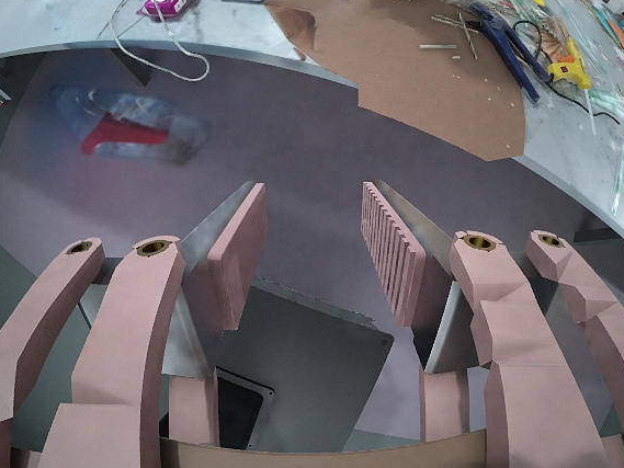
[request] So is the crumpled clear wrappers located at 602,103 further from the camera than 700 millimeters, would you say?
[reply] nope
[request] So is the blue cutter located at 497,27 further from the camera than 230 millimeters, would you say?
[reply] yep
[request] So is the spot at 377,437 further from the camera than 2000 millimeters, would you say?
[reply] nope
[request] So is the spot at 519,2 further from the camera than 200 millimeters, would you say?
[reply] yep
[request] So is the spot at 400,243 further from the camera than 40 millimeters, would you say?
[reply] yep
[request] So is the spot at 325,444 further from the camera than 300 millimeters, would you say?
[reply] yep
